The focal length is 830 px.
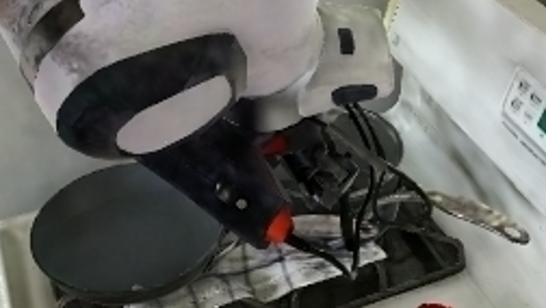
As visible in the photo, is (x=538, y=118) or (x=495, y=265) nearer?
(x=538, y=118)

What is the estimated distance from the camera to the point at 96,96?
0.435 meters

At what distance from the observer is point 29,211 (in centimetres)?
107.6

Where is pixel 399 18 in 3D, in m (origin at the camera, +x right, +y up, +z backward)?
(0.157, 0.168, -1.022)

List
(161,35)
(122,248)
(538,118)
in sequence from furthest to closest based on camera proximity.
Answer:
(122,248) → (538,118) → (161,35)

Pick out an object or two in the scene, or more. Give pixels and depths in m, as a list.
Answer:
- dark grey saucepan (451, 204): 0.799 m
- grate (451, 241): 0.919 m

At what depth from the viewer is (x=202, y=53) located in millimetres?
446

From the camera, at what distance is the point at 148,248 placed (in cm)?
92.6

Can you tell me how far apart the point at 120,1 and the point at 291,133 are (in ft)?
0.622

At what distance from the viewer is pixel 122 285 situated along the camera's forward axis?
0.884 meters

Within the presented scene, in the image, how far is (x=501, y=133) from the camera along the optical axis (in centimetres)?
85.3

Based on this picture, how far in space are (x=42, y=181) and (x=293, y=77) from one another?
0.619m

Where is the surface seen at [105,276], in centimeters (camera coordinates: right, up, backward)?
(-17.7, -13.0, -89.5)

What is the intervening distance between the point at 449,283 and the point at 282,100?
46.1cm

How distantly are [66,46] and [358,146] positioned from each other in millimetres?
210

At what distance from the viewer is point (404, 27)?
3.326 feet

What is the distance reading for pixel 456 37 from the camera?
918mm

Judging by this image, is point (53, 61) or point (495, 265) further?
point (495, 265)
